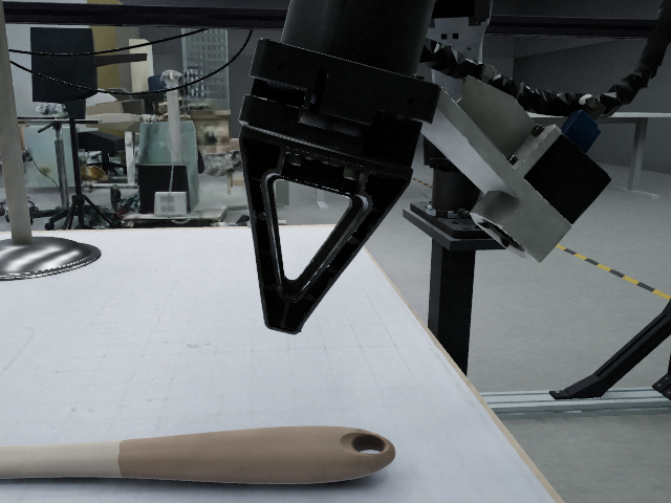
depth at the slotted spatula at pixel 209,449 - 24 centimetres
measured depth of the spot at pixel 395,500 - 24 centimetres
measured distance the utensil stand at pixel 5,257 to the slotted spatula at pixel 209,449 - 40 centimetres
